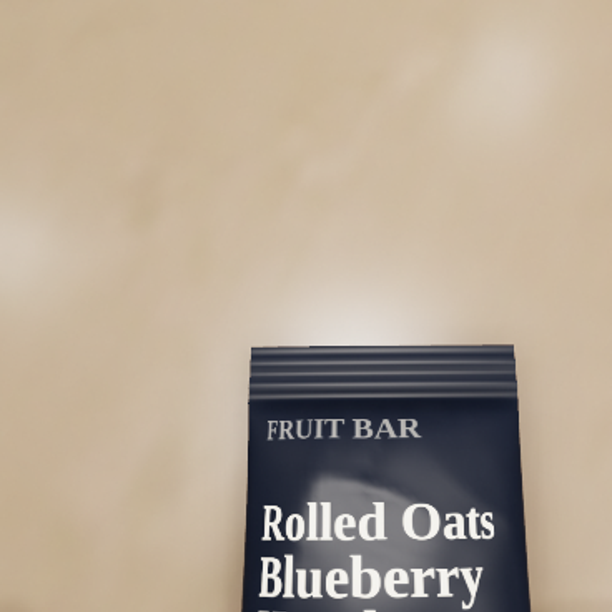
If you measured from the camera, how much farther would pixel column 341, row 108 be than pixel column 474, row 481? No need to be exact. Answer in a sentence.
=> The range offset of pixel column 341, row 108 beyond pixel column 474, row 481 is 4 centimeters.
If you measured from the camera, how much farther would pixel column 296, row 268 be than pixel column 471, row 567? No need to be exact. Answer in a sentence.
=> The range offset of pixel column 296, row 268 beyond pixel column 471, row 567 is 3 centimeters.
If you measured from the camera, how much farther would pixel column 484, row 88 be than pixel column 270, row 443? No need to be exact. Answer in a sentence.
=> The range offset of pixel column 484, row 88 beyond pixel column 270, row 443 is 3 centimeters.
From this vantage point, how far off is pixel column 556, row 503? No need to be exact. Answer in a sentence.
=> Relative to the camera, pixel column 556, row 503 sits at a depth of 16 centimeters.
Work out how far pixel column 270, row 443 is from pixel column 556, row 503. No need to be exact. Answer in a sentence.
=> A straight line from pixel column 270, row 443 to pixel column 556, row 503 would be 7 centimeters long.
For the log: distance between pixel column 341, row 108 and pixel column 471, row 567? No need to be exact. Answer in a sentence.
=> As the crow flies, pixel column 341, row 108 to pixel column 471, row 567 is 12 centimeters.
